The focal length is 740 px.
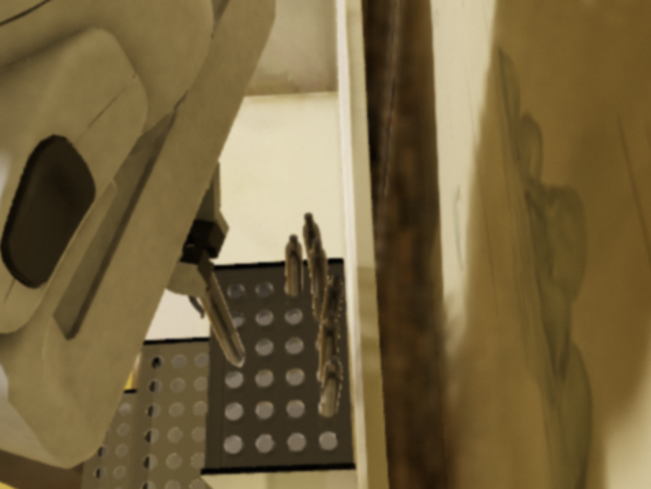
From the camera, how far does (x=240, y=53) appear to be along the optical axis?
0.277 metres

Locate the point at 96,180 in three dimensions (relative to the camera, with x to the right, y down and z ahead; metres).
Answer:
(-0.055, -0.015, 0.174)

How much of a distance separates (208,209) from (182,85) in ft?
0.365

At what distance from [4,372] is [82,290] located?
0.041m

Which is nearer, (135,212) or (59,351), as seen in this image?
(59,351)

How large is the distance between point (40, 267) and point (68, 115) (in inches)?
1.33

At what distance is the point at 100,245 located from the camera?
0.693 feet

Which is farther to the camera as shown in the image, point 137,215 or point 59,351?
point 137,215

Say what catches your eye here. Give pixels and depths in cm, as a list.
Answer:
- transparent slender cylinder (227, 335): 37.5 cm

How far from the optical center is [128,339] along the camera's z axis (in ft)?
0.748

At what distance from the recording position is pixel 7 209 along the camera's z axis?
14.9 centimetres

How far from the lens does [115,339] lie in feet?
0.725

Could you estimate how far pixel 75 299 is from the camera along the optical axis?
20.4 cm

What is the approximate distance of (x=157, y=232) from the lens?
237mm

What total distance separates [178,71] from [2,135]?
50 mm

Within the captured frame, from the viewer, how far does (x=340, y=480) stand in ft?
1.502

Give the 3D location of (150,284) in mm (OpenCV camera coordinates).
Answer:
(-57, 13, 236)

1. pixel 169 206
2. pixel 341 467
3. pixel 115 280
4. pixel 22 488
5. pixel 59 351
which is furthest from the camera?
pixel 22 488
